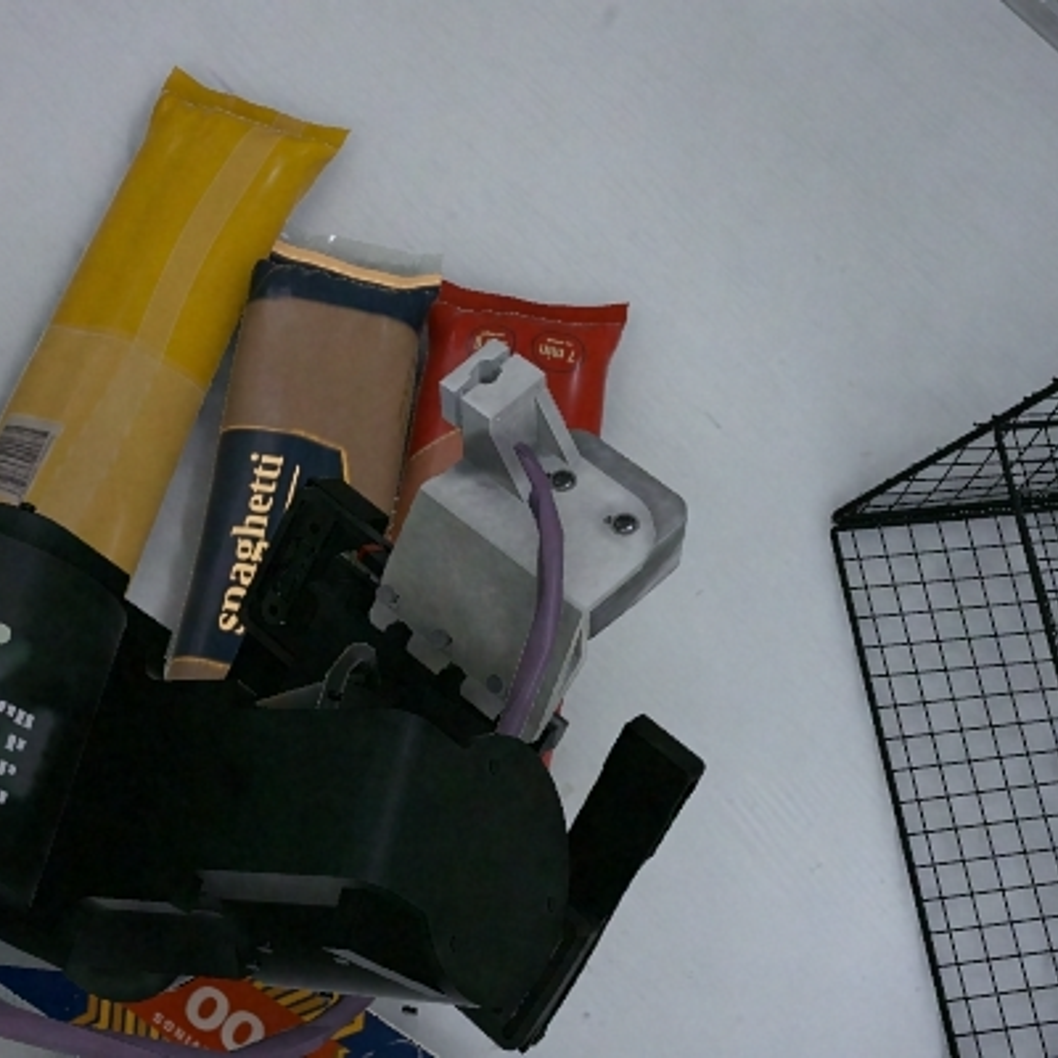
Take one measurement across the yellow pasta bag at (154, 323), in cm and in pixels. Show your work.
Real span ≈ 7.2 cm
Endpoints: (69, 282), (221, 355)
Span in pixels = √((221 - 69)² + (355 - 282)²) = 169 px
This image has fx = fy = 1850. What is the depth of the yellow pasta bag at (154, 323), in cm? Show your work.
Distance = focal length × real span / span in pixels = 1850 × 7.2 / 169 = 78.8 cm
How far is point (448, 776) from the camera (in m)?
0.370
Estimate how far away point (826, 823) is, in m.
0.728
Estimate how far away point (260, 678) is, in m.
0.556
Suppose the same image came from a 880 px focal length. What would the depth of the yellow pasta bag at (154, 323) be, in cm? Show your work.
Distance = focal length × real span / span in pixels = 880 × 7.2 / 169 = 37.5 cm
